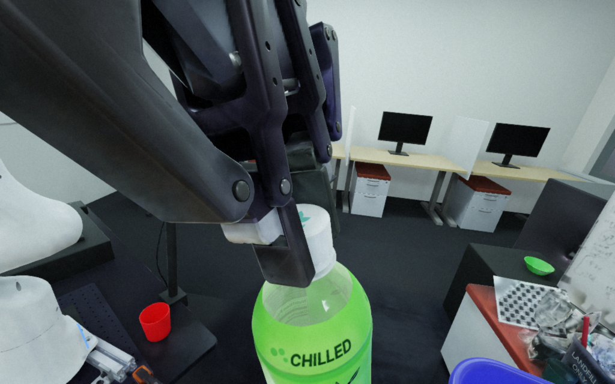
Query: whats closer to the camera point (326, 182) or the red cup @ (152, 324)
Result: point (326, 182)
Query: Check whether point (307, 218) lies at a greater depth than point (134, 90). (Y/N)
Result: Y
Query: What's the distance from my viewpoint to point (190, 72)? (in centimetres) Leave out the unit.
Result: 6
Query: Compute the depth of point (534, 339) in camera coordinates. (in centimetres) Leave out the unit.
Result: 93
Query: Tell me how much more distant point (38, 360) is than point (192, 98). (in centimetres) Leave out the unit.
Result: 40
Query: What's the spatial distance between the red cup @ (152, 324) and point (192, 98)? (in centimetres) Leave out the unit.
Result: 78
